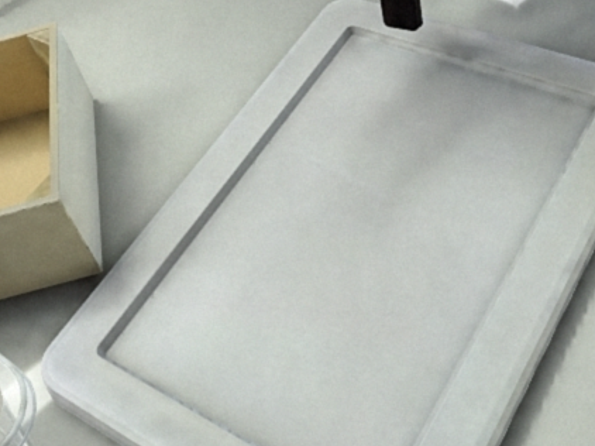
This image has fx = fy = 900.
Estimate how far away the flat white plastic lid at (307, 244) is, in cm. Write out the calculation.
Physical size ≈ 19.7 cm
Opposite edges: (181, 183), (541, 357)
Size in the image = √((541 − 181)² + (357 − 183)²) = 400 px
Depth = focal length × physical size / size in the image = 900 × 19.7 / 400 = 44.3 cm
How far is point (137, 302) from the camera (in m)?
0.434
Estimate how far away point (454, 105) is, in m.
0.482
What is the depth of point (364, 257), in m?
0.430
